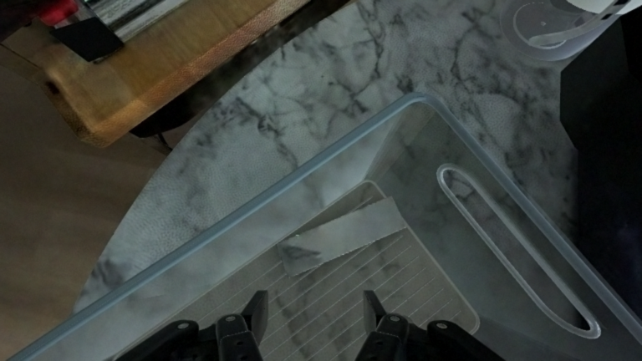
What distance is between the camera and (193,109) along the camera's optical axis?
35.1cm

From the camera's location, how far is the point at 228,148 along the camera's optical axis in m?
0.229

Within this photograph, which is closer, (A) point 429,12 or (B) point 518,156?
(B) point 518,156

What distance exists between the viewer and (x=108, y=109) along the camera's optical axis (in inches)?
10.52

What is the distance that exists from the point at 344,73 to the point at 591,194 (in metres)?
0.222

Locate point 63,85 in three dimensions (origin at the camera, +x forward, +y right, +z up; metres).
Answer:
(0.273, -0.275, 0.102)

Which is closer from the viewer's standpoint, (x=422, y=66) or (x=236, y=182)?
(x=236, y=182)

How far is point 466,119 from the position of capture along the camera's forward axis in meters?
0.234

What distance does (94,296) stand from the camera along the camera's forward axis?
0.662 ft

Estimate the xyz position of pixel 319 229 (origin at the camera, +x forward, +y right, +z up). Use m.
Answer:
(0.192, -0.001, -0.037)

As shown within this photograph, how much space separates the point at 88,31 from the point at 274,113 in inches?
8.04

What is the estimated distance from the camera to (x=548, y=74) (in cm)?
24.3

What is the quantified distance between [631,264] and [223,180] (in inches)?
11.48

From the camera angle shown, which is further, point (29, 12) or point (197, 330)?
point (29, 12)

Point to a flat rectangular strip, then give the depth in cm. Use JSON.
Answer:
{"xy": [328, 246], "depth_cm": 18.9}

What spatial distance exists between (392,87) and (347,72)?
0.045 m

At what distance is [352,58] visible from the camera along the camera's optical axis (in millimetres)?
249

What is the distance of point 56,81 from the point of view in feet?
0.899
